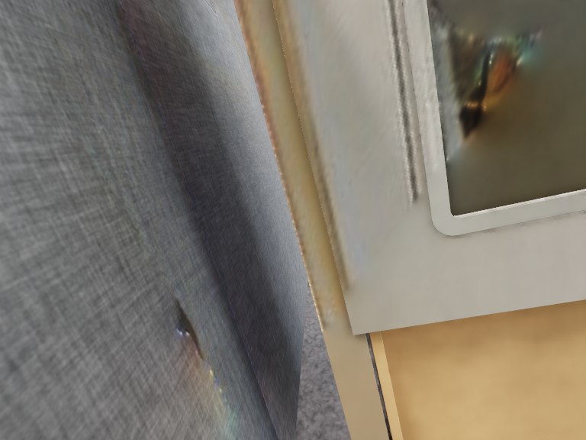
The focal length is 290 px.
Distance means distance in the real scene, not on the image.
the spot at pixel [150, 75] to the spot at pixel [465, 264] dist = 26.4 centimetres
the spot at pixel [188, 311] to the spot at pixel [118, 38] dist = 18.8 centimetres
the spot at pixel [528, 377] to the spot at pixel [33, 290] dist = 38.4 centimetres
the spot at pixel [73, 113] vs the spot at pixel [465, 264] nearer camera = the spot at pixel [73, 113]
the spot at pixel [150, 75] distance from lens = 22.2 centimetres
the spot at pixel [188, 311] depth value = 20.2 centimetres
